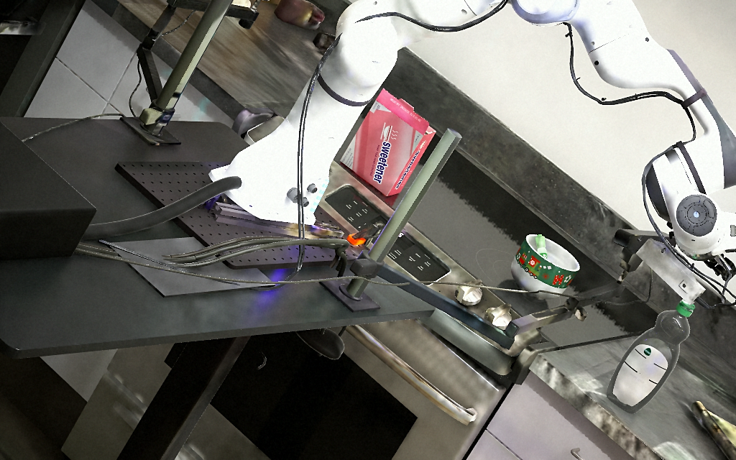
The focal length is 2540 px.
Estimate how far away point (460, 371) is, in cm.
480.6
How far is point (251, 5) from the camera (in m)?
5.643
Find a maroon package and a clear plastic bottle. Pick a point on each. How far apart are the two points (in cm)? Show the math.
Maroon package: pixel (287, 11), depth ~ 564.5 cm
Clear plastic bottle: pixel (657, 357), depth ~ 466.4 cm
Offset across the image ~ 101.2 cm
Depth offset = 564.5 - 466.4 = 98.1 cm
Distance = sqrt(offset across the image**2 + depth offset**2) = sqrt(101.2**2 + 98.1**2) = 140.9 cm
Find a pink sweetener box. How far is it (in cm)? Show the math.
Location: (384, 136)
Edge pixels: (367, 181), (411, 105)
Size in pixels = sqrt((411 - 367)**2 + (181 - 105)**2) = 88 px
Physical size ~ 18.1 cm
Distance = focal length * physical size / size in pixels = 2540 * 18.1 / 88 = 522.4 cm
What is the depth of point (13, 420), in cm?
546.9
